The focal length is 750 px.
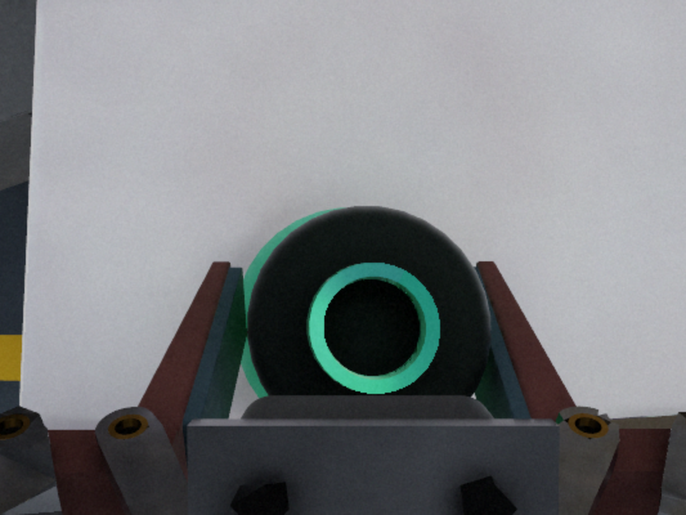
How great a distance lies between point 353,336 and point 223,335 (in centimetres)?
2.9

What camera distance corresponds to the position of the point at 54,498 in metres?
0.104

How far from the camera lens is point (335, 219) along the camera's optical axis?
14.4cm

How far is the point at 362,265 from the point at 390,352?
0.060 ft

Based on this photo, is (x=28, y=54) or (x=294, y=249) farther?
(x=28, y=54)

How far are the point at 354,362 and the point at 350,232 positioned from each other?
0.024 m

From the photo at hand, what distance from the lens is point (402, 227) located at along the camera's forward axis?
141mm

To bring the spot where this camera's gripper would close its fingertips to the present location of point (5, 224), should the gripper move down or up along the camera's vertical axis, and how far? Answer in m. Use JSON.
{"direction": "up", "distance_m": 0.055}

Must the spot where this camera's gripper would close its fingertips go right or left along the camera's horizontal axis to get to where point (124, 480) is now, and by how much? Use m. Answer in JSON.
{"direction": "left", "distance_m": 0.033}

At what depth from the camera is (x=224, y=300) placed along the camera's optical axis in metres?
0.164

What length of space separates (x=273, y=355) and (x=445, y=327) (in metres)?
0.032

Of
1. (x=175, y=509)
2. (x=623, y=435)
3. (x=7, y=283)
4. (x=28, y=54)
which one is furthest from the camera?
(x=7, y=283)

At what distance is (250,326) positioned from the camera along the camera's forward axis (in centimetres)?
14.6

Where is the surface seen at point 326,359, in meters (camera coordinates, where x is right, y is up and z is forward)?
(-0.003, -0.018, 0.131)

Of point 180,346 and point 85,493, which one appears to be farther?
point 180,346

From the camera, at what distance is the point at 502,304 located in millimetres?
161

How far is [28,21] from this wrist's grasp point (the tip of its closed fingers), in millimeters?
605

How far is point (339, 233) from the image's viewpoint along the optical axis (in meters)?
0.141

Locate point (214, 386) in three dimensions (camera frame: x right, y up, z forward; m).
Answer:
(-0.024, -0.024, 0.141)

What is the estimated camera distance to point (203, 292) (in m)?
0.166

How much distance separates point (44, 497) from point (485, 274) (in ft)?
0.347

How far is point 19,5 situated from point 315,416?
0.716m

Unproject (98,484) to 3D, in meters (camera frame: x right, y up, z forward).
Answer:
(-0.037, -0.035, 0.115)

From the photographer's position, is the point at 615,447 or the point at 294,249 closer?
the point at 615,447

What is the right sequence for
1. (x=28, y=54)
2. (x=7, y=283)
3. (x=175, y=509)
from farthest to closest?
(x=7, y=283) → (x=28, y=54) → (x=175, y=509)

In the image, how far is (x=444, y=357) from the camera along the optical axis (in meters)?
0.139

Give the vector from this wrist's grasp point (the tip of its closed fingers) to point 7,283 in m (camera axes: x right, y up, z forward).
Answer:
(-0.468, -0.027, 0.855)
